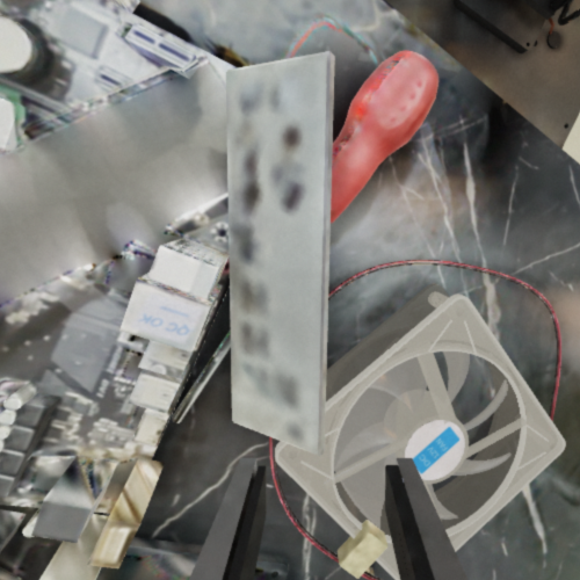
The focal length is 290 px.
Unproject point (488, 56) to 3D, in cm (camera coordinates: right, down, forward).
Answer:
(36.4, -42.8, 41.7)

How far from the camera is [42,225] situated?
0.430ft

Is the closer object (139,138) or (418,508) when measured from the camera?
(418,508)

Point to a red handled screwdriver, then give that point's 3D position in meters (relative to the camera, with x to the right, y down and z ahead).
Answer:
[408,95], at (0.050, -0.083, 0.103)

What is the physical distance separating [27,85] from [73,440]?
15.4 centimetres

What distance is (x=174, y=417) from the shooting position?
16.6 cm

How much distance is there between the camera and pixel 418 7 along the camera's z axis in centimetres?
39.0

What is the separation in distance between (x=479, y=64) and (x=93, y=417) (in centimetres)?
68.8

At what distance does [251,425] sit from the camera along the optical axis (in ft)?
0.51

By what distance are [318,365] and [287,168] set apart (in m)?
0.08

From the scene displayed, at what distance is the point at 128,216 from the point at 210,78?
7.0 cm

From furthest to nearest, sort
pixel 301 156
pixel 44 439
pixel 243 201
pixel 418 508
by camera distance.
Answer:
pixel 44 439 → pixel 243 201 → pixel 301 156 → pixel 418 508

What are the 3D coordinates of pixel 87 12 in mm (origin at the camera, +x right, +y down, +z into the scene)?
(-79, -112, 107)

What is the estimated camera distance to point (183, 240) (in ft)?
0.42

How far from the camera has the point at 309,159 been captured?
0.10 m

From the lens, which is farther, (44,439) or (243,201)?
(44,439)

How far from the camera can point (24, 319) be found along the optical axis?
14.3 cm

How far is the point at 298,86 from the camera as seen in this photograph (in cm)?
9.6
